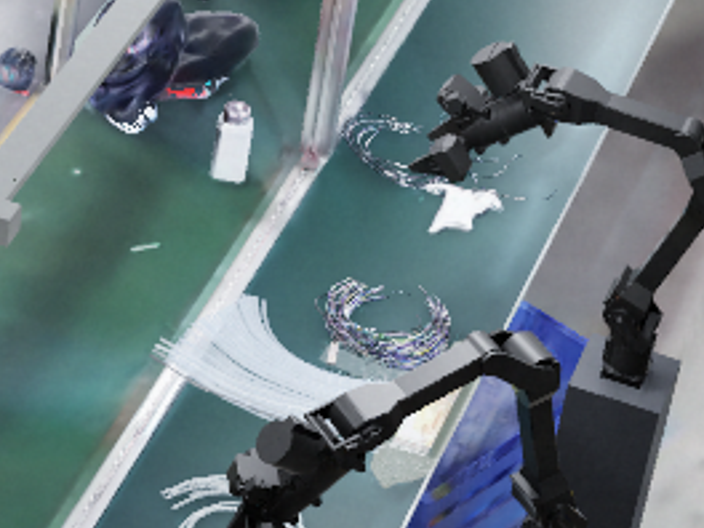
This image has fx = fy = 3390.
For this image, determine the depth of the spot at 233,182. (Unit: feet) 17
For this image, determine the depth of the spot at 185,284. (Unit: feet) 16
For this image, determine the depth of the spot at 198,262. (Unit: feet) 17
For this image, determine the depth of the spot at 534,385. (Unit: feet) 14
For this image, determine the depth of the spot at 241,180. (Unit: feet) 17
